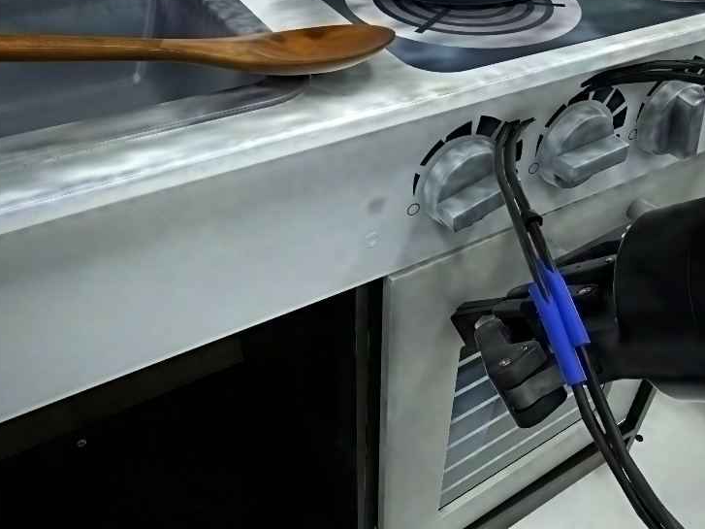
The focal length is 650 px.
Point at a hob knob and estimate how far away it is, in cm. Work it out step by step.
Pixel: (583, 135)
Edge pixels: (539, 167), (613, 127)
Size in pixels = √((613 − 539)² + (167 − 127)²) = 84 px
Real size ≈ 4.4 cm
Depth = focal length × real size ÷ size in pixels = 650 × 4.4 ÷ 84 = 34.0 cm
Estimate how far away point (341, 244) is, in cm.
28.0
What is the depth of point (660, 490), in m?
0.68
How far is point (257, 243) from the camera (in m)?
0.25
